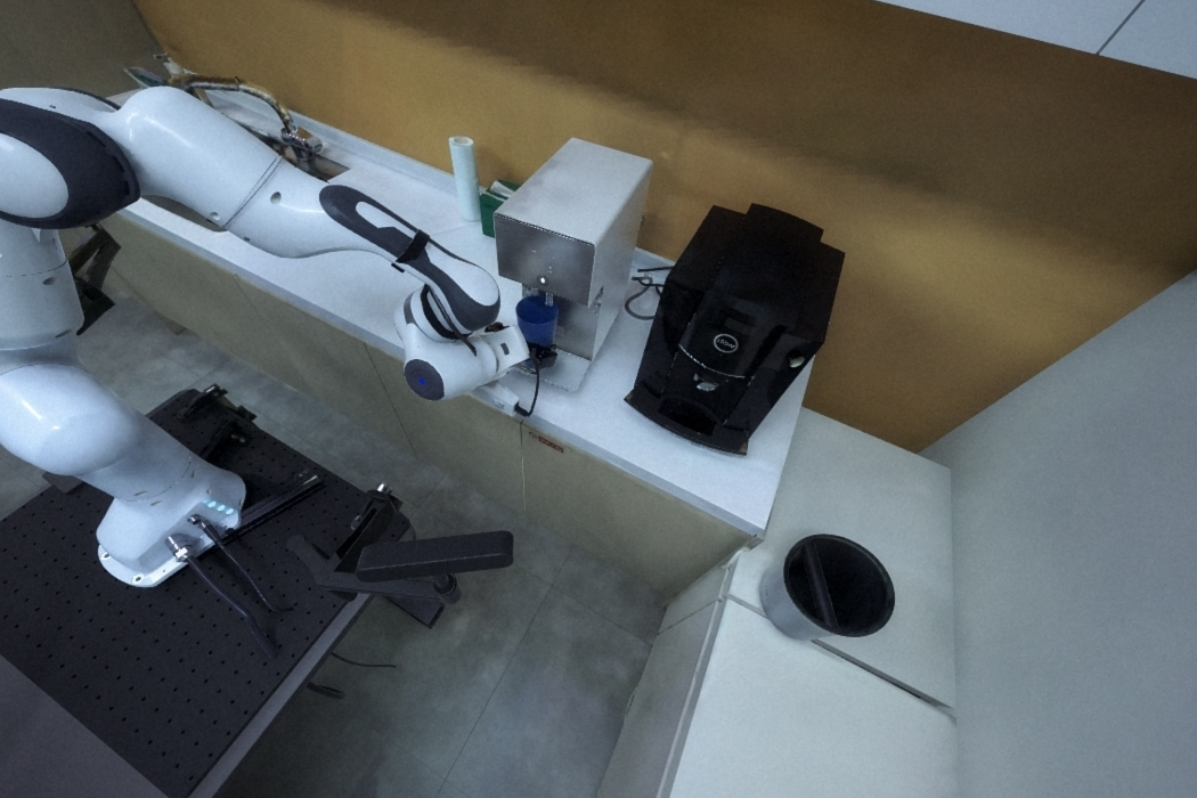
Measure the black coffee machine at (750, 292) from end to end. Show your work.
Actual size ≈ 48.6 cm
Opposite edges: (698, 443), (780, 209)
Size in the image = √((780 - 698)² + (443 - 209)²) = 248 px
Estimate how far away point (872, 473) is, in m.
1.086
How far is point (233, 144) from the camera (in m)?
0.455
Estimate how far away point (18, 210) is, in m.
0.376
